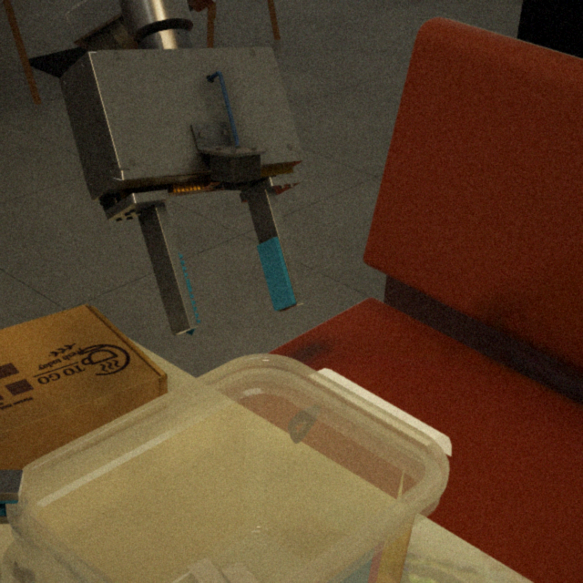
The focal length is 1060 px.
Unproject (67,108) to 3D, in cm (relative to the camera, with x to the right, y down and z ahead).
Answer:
(-14.2, -11.6, 67.2)

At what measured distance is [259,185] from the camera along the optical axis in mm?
716

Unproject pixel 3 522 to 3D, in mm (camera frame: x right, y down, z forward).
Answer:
(-179, 143, 659)

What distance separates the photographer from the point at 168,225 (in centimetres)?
65.9

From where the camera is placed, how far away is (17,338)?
39.48 inches

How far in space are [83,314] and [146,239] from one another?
0.40m

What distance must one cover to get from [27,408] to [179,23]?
0.38 meters

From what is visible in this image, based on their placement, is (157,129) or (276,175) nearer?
(157,129)

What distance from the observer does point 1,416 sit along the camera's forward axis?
0.90m

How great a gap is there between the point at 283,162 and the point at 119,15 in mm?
310

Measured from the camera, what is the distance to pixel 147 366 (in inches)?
38.32

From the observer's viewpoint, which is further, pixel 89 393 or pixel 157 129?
pixel 89 393

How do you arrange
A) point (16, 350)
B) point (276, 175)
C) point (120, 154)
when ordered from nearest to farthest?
1. point (120, 154)
2. point (276, 175)
3. point (16, 350)

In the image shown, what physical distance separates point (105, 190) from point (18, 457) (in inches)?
13.48

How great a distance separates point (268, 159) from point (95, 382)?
336 millimetres

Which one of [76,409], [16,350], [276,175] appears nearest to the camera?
[276,175]

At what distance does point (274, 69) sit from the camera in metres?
0.73

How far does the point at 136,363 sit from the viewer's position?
3.207 ft

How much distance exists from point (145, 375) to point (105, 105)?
37.3 cm

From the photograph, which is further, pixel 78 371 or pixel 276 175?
pixel 78 371

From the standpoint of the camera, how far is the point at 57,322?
1031 millimetres

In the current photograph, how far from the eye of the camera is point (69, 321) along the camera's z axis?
103.4 centimetres

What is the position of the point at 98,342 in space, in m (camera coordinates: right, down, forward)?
(-0.182, 0.048, 1.005)
